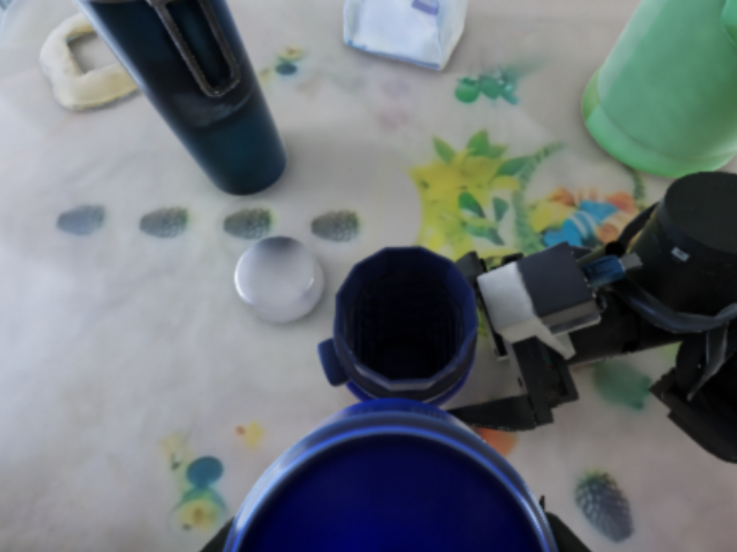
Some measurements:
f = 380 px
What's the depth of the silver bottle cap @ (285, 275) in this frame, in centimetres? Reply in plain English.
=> The silver bottle cap @ (285, 275) lies at roughly 32.0 cm from the camera.
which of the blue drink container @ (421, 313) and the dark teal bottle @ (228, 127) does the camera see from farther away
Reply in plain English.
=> Given the blue drink container @ (421, 313) and the dark teal bottle @ (228, 127), the farther one from the lens is the dark teal bottle.
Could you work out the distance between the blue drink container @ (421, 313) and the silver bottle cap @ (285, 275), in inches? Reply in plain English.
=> The 3D distance between the blue drink container @ (421, 313) and the silver bottle cap @ (285, 275) comes to 5.4 in.
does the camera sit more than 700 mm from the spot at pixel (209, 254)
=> no
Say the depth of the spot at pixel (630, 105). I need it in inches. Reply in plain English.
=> The spot at pixel (630, 105) is at a depth of 13.4 in.
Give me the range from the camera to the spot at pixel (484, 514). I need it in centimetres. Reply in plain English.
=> Along the camera's viewing axis, the spot at pixel (484, 514) is 6.8 cm out.
